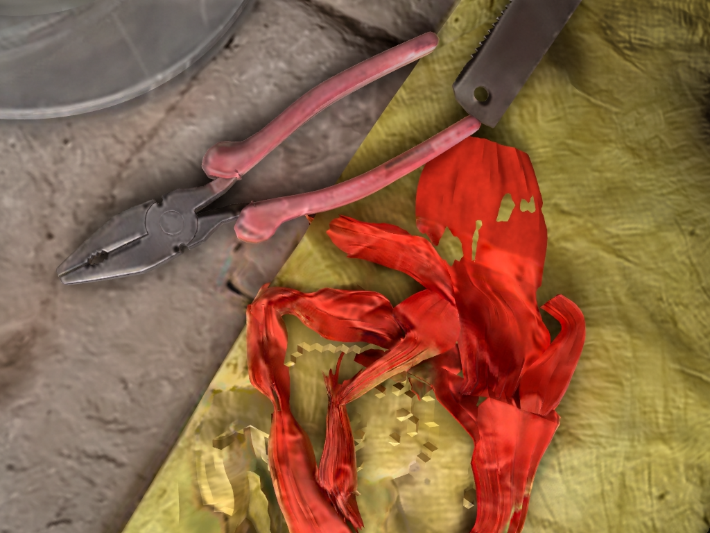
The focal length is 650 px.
> Find the distance between the long saw blade at (532, 24) and the camera. No need to be exact. Don't use digits.
Thirty-three centimetres.
> Where along the depth axis is the red handled pliers at (174, 230), counting from the camera? No need to be exact. Don't use digits.
Thirty centimetres.
> Give the depth of the surface at (474, 198) relative to the camera. No need to be exact. Don't use digits.
Thirty-two centimetres.
> Say the depth of the red cloth at (479, 314). No need to be exact. Don't use digits.
Thirty centimetres.
> What depth does the camera see the surface at (308, 432) at? No need to be exact. Don't use digits.
Thirty centimetres.
> Looking at this photo, what's the depth of the surface at (440, 457)? No need to be exact. Don't use digits.
Thirty centimetres.
